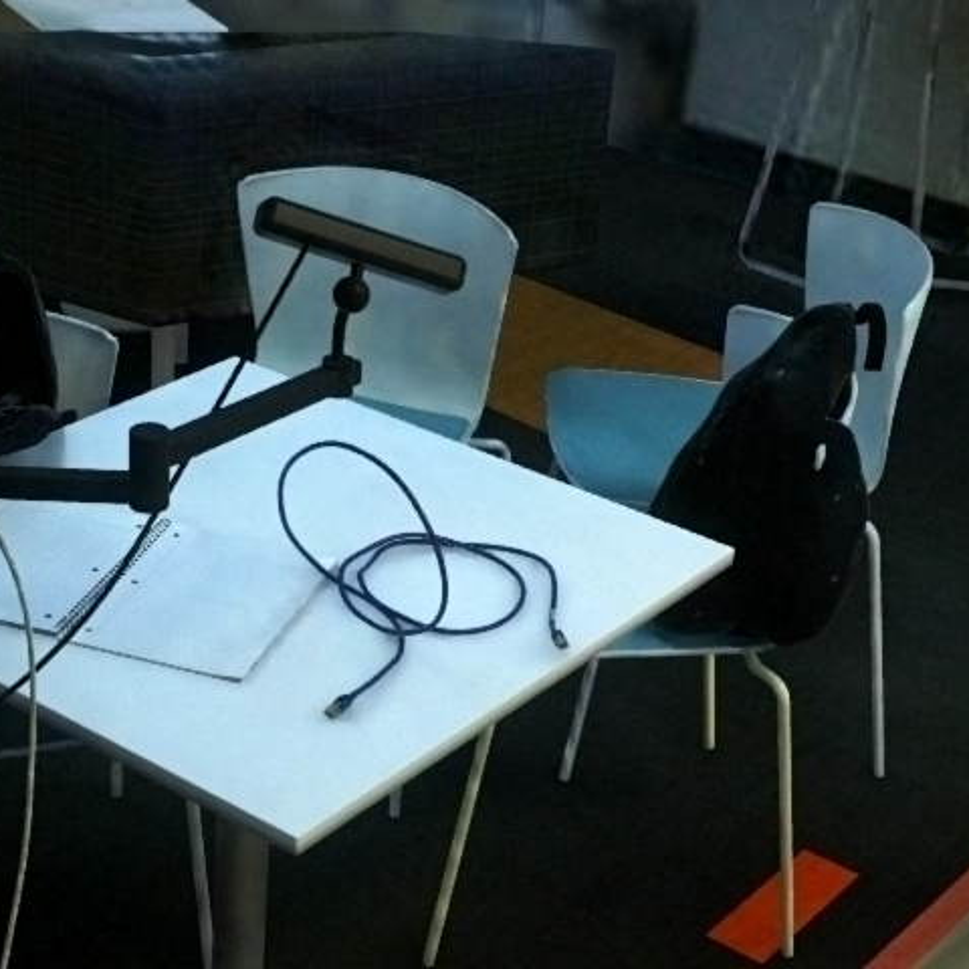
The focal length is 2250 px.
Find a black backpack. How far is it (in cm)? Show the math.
Pixel: (792, 388)
Edge pixels: (747, 635), (775, 339)
Size in pixels = sqrt((775 - 747)^2 + (635 - 339)^2) = 297 px
Actual size: about 38.3 cm
Depth = focal length * actual size / size in pixels = 2250 * 38.3 / 297 = 290.2 cm
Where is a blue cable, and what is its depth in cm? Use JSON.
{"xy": [435, 542], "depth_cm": 221.6}
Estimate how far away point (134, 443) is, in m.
1.625
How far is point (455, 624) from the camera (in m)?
2.357
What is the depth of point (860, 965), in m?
3.039
